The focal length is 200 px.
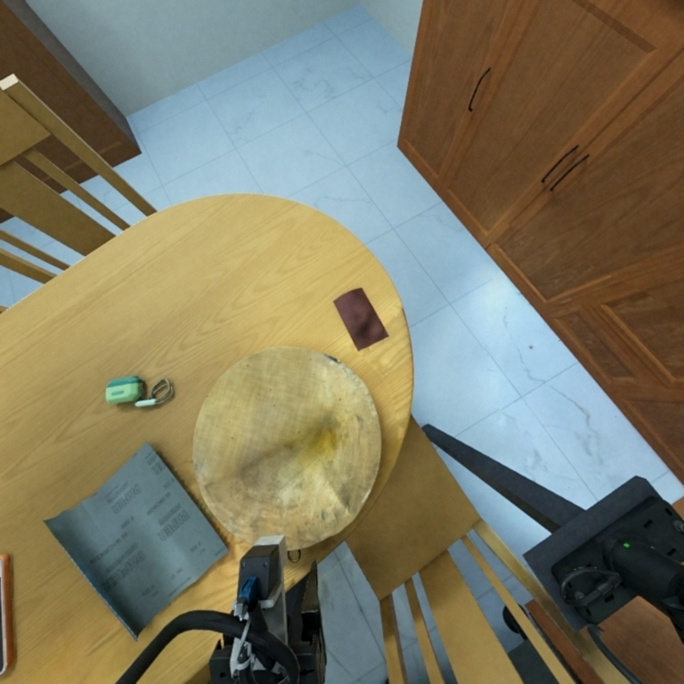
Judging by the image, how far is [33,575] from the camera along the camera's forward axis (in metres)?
0.348

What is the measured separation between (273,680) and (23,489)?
0.569 m

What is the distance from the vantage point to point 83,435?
15.36 inches

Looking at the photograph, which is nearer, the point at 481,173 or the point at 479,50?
the point at 479,50

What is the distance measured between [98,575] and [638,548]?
78.6 centimetres

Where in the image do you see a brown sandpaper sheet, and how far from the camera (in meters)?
(360, 326), 0.396 meters

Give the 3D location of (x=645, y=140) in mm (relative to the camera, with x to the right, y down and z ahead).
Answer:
(890, -592, 597)

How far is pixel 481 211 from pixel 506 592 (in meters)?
1.511

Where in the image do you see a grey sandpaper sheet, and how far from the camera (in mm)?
(131,520), 354 mm

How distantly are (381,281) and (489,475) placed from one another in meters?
0.558

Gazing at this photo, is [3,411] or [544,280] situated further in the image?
[544,280]

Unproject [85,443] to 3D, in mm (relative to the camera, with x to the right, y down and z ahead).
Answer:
(-487, 192, 387)

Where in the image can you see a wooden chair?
[391,551]

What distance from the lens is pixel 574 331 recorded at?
1.027m

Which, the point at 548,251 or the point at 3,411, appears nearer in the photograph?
the point at 3,411

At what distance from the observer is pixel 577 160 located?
0.728 meters

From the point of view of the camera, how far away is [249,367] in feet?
1.150

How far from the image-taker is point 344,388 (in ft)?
1.100

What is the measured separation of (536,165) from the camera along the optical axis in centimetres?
83.5

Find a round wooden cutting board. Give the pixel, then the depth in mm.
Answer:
(279, 429), 328 mm

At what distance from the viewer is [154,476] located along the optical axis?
0.359 meters
